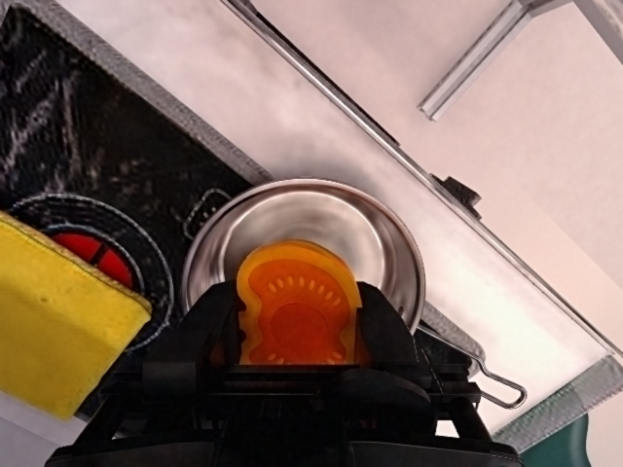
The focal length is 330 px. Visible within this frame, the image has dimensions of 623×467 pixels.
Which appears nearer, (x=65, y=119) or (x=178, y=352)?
(x=178, y=352)

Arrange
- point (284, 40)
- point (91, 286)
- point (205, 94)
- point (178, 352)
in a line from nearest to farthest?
point (178, 352) < point (205, 94) < point (91, 286) < point (284, 40)

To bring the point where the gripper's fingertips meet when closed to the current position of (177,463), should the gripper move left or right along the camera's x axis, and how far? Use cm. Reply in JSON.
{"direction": "left", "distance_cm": 2.2}

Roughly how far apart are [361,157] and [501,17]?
591mm

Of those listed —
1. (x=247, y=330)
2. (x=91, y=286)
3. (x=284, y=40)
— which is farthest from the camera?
(x=284, y=40)

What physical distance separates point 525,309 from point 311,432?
15.3 centimetres

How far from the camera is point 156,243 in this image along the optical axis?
0.158 m

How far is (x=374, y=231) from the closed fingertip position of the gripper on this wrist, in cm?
5.0

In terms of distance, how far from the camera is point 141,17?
128mm

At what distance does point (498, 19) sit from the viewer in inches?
21.55

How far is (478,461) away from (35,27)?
198 millimetres

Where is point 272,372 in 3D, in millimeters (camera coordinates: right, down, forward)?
(-11, 38, 91)

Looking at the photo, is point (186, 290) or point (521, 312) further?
point (521, 312)

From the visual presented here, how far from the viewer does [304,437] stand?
0.217 feet

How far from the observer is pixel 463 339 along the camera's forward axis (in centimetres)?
17.4

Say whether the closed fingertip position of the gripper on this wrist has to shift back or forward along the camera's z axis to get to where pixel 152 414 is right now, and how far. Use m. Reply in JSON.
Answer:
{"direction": "back", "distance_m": 0.051}

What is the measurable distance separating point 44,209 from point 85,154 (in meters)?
0.036

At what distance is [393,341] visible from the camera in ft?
0.290

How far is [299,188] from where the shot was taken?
0.470 ft

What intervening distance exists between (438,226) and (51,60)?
178mm

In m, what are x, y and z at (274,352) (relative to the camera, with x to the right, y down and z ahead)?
(-0.013, 0.043, 0.118)

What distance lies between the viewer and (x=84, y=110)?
137 mm

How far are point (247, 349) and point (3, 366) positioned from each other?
0.158m

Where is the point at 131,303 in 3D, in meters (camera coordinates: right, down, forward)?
(-0.088, 0.034, 0.162)

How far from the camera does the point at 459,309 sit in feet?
0.567

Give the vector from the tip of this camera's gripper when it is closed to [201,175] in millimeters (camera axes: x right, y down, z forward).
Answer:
(-43, -55, 15)

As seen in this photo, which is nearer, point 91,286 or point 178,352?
point 178,352
